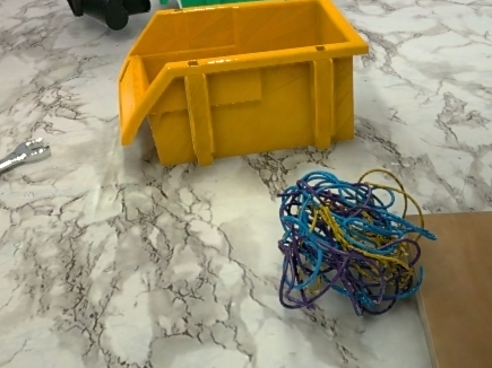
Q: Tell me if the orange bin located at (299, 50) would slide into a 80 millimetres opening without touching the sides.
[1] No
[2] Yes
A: 1
